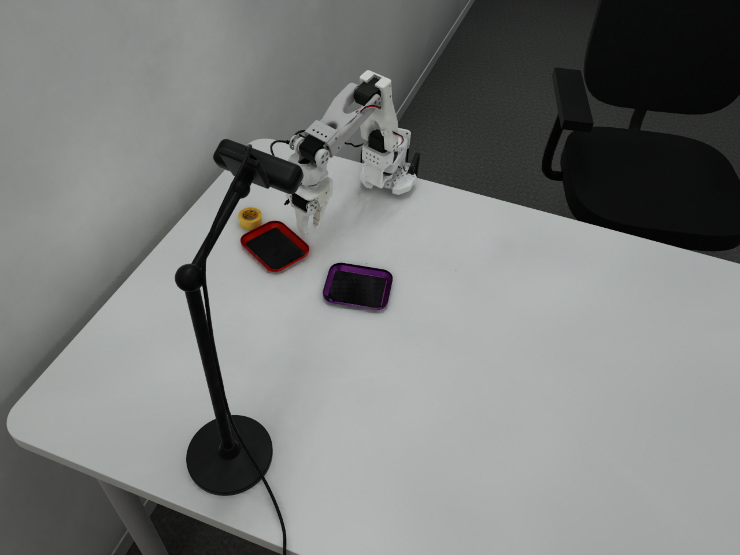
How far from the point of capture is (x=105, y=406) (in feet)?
2.752

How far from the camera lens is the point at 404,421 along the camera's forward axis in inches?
33.44

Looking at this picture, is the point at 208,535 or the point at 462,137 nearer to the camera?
the point at 208,535

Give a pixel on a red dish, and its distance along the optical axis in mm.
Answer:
(264, 239), 1079 mm

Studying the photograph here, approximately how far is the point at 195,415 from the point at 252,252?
0.319m

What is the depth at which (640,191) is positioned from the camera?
1.636m

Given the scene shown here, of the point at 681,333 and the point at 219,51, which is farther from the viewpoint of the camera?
the point at 219,51

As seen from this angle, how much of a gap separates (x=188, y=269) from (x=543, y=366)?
23.24 inches

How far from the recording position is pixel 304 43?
1506 mm

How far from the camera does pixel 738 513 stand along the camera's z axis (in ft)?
2.576

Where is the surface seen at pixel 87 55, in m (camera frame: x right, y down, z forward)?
(-0.388, -0.305, 0.839)

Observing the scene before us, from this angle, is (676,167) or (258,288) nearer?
(258,288)

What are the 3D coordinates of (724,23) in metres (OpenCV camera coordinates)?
(0.930, -0.666, 1.604)

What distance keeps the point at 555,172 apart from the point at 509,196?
622 millimetres

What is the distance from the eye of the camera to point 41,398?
841mm

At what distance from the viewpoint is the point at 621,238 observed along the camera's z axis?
113.8cm

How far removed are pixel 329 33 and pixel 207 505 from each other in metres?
1.291

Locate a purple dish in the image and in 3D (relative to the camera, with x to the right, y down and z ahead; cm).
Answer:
[340, 291], at (-4.9, 2.3, 100.4)

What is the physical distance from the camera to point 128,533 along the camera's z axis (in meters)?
1.370
